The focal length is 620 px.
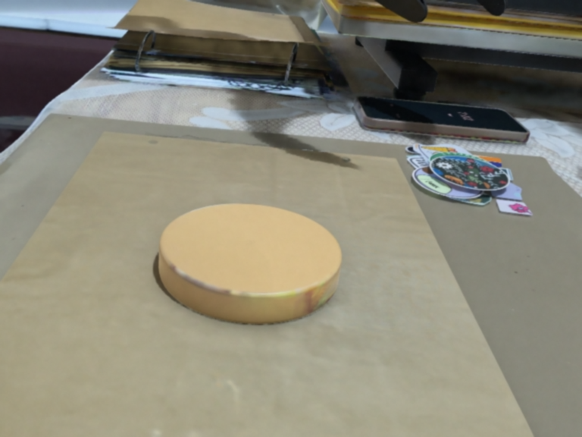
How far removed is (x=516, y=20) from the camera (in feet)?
1.908

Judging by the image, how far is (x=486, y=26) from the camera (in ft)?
1.920

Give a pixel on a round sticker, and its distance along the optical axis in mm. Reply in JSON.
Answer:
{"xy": [444, 169], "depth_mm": 471}

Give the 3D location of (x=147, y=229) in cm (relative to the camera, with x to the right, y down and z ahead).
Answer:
(-8.2, 0.6, 35.5)

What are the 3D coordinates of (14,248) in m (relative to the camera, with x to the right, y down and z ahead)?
(-0.144, 0.016, 0.326)

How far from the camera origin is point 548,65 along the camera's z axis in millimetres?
753

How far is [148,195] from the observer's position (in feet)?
1.291

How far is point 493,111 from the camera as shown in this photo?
2.074 ft

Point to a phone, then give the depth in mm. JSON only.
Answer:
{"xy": [483, 117], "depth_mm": 611}

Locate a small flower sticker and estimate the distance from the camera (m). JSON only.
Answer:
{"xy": [520, 206], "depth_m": 0.443}

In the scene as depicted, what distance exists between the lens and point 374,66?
81.2 cm

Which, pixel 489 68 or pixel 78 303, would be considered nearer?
pixel 78 303

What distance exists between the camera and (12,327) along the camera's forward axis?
267 mm

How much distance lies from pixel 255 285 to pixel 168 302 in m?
0.044

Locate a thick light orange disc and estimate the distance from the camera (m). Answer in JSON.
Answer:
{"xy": [291, 252], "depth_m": 0.316}

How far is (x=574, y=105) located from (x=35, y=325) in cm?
67.4

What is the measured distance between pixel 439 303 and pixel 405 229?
80 millimetres

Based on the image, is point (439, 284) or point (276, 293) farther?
point (439, 284)

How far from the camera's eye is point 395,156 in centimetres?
51.1

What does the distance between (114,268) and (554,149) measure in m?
0.437

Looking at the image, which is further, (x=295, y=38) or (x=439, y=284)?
(x=295, y=38)
